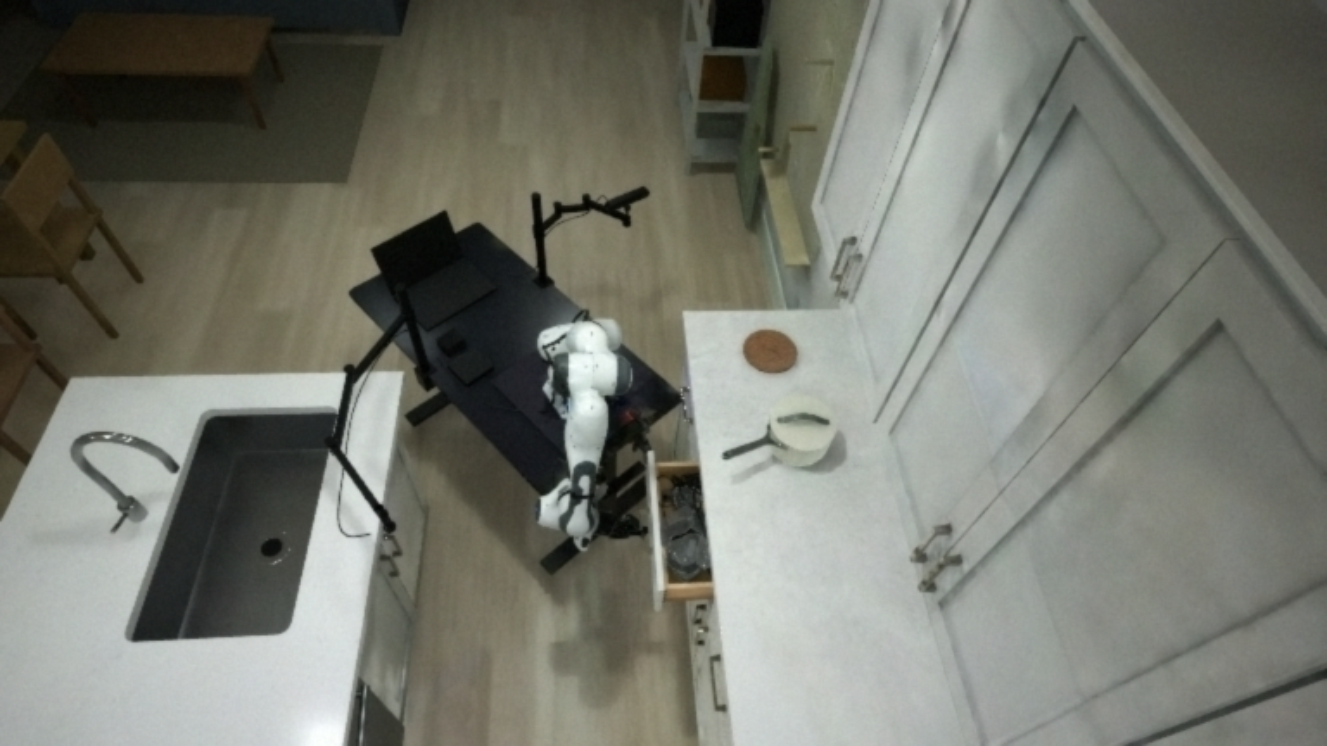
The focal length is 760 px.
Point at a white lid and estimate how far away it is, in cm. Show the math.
Location: (799, 420)
Opposite edges: (769, 423), (835, 423)
Size in the image = 835 − 769 = 66 px
Real size ≈ 20.2 cm
Depth = focal length × real size / size in the image = 760 × 20.2 / 66 = 232.6 cm
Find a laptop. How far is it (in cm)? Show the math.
Location: (441, 296)
Opposite edges: (407, 229), (457, 314)
Size in the image = √((457 − 407)² + (314 − 229)²) = 99 px
Real size ≈ 35.3 cm
Depth = focal length × real size / size in the image = 760 × 35.3 / 99 = 271.0 cm
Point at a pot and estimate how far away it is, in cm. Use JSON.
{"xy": [814, 456], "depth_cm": 225.8}
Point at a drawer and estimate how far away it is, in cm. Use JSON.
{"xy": [666, 581], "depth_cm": 218.0}
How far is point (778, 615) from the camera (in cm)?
203.2
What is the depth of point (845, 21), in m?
2.79
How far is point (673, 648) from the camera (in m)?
2.90
